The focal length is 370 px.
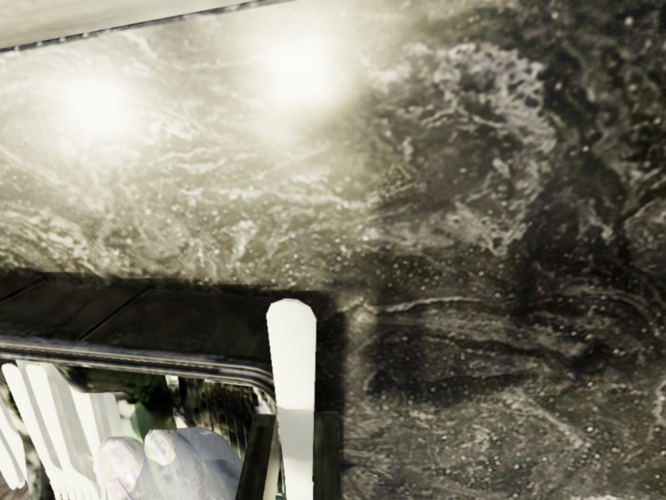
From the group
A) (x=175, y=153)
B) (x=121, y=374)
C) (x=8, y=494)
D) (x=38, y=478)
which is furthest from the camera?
(x=8, y=494)

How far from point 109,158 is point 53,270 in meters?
0.100

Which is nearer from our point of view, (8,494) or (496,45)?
(496,45)

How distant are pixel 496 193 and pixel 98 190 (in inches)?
9.10

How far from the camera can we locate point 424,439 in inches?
11.11

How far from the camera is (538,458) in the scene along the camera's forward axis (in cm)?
27.7

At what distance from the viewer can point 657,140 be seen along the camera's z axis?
18.3 centimetres

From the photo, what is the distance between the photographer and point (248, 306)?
23.0 centimetres

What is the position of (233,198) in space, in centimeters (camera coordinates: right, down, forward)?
(-5.9, -3.1, 21.8)

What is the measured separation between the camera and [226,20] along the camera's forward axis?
7.11 inches

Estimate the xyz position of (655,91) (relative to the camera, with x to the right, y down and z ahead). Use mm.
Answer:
(147, -72, 174)

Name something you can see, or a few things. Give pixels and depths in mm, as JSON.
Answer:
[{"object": "disposable knife", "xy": [298, 316], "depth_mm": 94}, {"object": "disposable fork", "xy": [42, 383], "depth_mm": 218}]

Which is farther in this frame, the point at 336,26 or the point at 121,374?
the point at 121,374

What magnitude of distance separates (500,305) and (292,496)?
0.531 feet

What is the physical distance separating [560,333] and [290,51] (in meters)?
0.223

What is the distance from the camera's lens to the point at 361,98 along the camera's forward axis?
0.189 m

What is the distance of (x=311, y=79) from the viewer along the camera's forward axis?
187mm

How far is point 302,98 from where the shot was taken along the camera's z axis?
19.1cm
